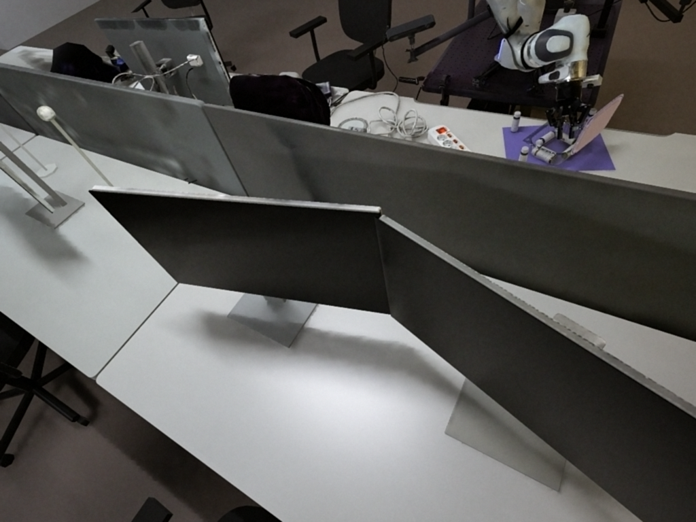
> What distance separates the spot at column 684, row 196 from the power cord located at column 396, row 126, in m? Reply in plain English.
Straight-line distance, the spot at column 684, row 196 to the power cord located at column 396, row 126: 1.06 metres.
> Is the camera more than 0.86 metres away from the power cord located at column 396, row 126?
Yes.
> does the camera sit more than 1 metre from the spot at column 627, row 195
No.
